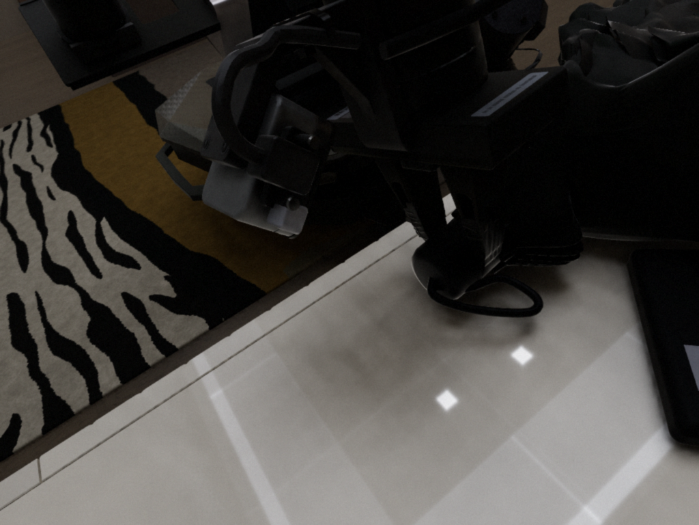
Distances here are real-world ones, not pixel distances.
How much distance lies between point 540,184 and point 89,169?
1.525 m

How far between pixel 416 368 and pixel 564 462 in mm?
75

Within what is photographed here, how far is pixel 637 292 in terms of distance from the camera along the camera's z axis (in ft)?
0.702

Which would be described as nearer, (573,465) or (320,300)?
(573,465)

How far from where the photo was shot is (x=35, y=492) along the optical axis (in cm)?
21.3

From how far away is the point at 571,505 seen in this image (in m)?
0.166

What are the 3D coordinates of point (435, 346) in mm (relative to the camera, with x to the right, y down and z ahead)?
(46, 44, 225)

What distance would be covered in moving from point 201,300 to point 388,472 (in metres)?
0.765

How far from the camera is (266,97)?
0.440 feet

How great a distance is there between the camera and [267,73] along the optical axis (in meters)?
0.132

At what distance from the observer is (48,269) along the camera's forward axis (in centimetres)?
105.6

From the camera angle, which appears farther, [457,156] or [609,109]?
[609,109]

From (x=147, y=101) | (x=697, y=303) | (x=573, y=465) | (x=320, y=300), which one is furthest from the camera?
(x=147, y=101)

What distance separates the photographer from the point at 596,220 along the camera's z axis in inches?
8.92

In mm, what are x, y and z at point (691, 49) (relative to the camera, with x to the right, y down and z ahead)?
(140, -87, 175)

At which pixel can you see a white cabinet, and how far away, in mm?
(98,428), 231 mm

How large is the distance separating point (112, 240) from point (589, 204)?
1.132 metres

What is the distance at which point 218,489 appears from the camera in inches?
7.74
